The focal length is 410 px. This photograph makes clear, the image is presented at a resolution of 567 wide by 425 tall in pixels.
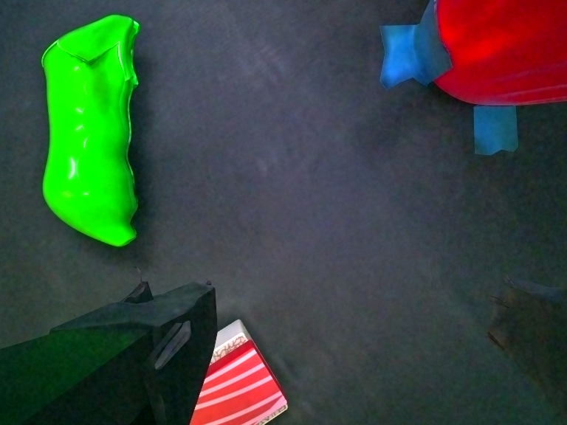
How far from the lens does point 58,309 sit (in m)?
0.171

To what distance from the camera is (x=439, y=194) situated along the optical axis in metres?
0.200

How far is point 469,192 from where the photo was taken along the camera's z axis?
20.3 centimetres

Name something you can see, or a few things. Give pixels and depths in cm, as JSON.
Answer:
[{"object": "green pea pod", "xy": [71, 189], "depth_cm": 13.7}]

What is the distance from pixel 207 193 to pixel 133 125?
0.043 m

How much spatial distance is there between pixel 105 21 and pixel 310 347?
0.521 feet

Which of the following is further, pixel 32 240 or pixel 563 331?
pixel 32 240

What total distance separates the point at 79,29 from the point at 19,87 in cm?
4.7

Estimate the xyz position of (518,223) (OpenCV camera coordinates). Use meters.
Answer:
(0.120, 0.006, 0.207)

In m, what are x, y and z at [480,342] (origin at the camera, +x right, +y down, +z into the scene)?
(0.099, 0.065, 0.204)

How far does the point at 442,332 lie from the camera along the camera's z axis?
20.0cm

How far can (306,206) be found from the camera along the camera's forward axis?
0.619 feet

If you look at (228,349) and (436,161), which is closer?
(228,349)

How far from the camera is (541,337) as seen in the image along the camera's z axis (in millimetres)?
70

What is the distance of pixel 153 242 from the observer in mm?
177

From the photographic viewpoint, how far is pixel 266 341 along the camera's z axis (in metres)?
0.186

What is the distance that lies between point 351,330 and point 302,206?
0.063 m

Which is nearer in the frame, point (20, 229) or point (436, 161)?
point (20, 229)
